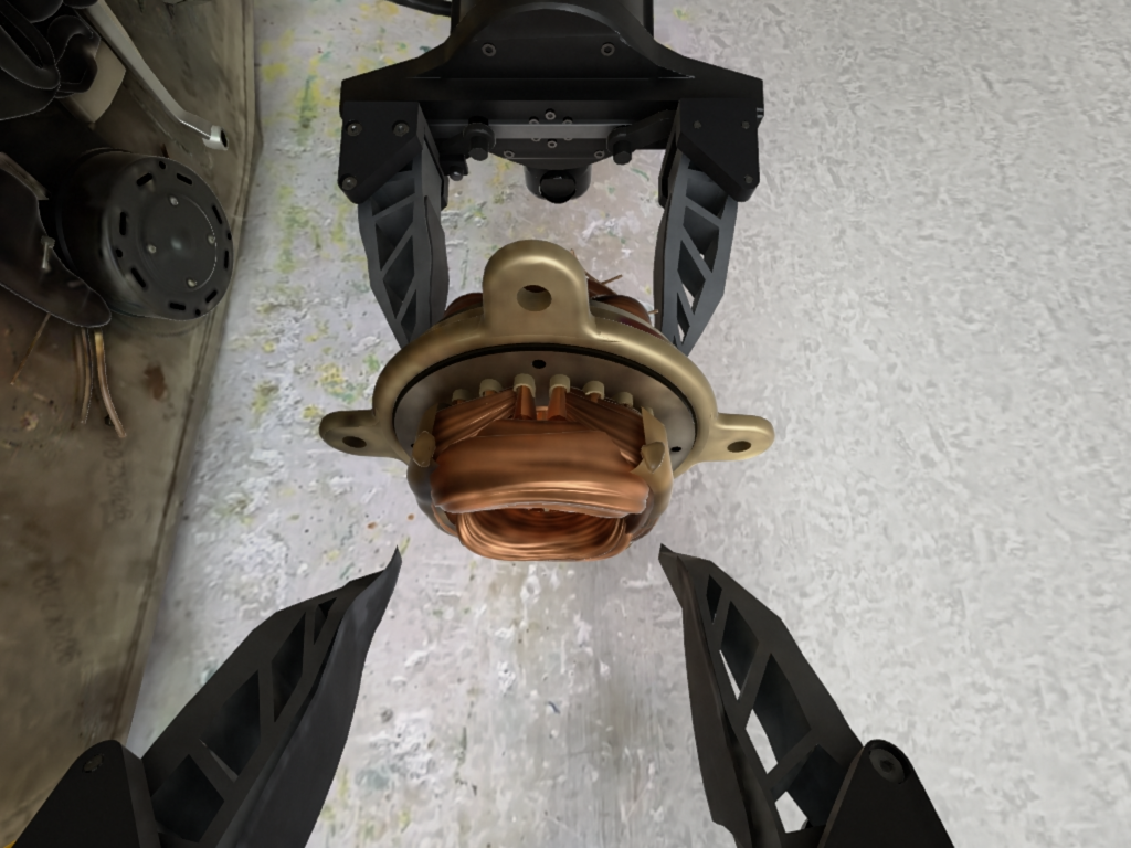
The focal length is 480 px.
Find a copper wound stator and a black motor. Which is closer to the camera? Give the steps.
Copper wound stator: pixel (577, 381), depth: about 12.0 cm
Black motor: pixel (123, 247), depth: about 24.9 cm
Depths: 12.0 < 24.9
Closer to the camera: copper wound stator
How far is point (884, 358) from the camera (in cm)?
37.6
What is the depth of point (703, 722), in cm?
10.3
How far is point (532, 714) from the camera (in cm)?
31.3
